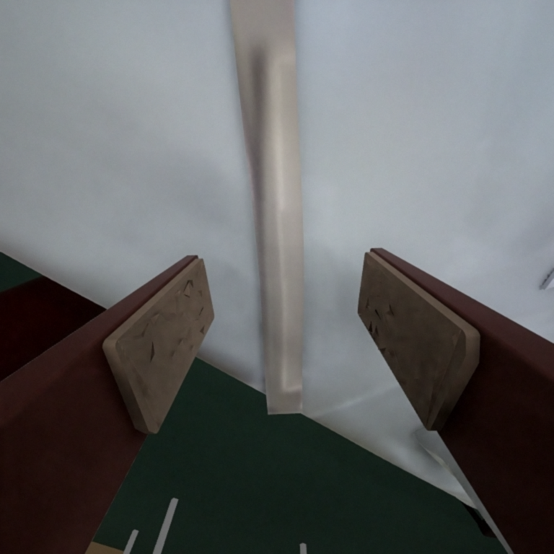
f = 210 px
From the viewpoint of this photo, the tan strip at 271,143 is 3 inches away.
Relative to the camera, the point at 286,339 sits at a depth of 5 inches.
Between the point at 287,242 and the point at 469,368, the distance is 3 inches.
